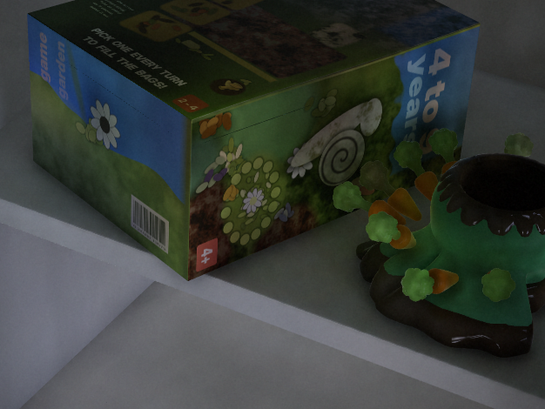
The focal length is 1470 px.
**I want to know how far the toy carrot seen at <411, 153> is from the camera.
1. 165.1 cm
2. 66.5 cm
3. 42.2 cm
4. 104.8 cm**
4.

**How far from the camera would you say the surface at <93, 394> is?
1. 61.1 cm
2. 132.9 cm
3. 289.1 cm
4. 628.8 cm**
2.

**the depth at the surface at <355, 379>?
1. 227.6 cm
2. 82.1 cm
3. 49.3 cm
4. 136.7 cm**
4.

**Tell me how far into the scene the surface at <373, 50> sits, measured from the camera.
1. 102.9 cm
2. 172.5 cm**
1.

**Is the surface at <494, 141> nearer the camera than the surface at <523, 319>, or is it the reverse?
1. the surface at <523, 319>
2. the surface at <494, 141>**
1.

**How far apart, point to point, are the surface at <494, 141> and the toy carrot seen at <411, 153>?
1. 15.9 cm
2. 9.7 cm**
1.

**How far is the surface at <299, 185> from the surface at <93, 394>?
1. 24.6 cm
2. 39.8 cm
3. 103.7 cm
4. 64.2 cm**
2.

